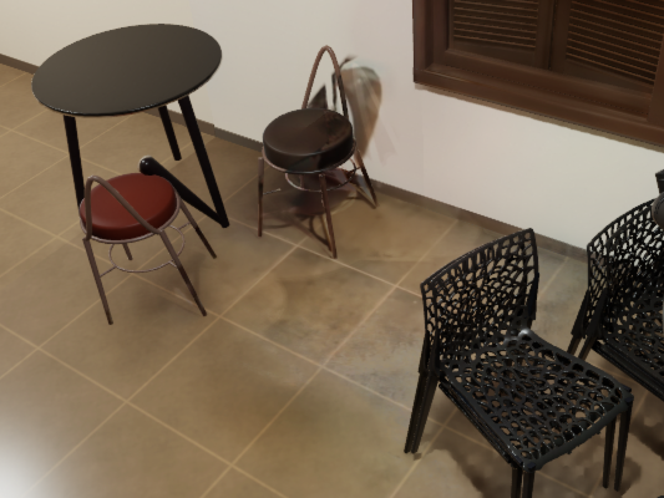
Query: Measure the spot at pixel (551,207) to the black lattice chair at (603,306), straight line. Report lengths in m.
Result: 1.02 meters
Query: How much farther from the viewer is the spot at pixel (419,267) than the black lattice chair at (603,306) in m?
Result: 1.07 meters
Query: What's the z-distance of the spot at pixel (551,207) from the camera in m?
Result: 3.26 meters
